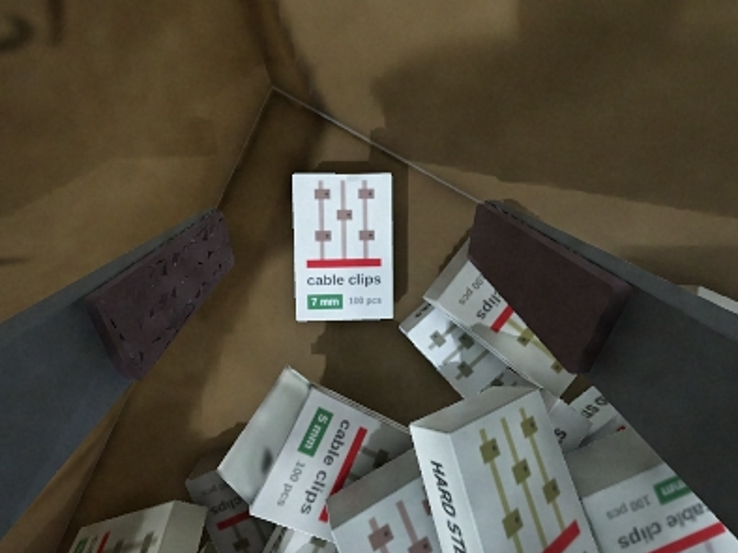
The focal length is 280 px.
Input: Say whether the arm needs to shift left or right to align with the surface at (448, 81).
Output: Right.
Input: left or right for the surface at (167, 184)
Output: Left.
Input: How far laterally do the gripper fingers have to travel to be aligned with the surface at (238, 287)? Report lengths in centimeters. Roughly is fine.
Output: Left 8 cm.
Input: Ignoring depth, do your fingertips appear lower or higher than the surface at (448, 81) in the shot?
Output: Lower.
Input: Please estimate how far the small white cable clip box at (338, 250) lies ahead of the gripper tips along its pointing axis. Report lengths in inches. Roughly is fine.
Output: ~3 in.
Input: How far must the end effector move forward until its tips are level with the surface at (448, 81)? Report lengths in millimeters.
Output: ~48 mm.
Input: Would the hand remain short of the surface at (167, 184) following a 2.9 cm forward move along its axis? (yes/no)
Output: Yes.
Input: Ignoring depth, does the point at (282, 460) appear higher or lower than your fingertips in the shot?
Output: Lower.
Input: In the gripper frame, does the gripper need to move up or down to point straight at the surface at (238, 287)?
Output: Down.
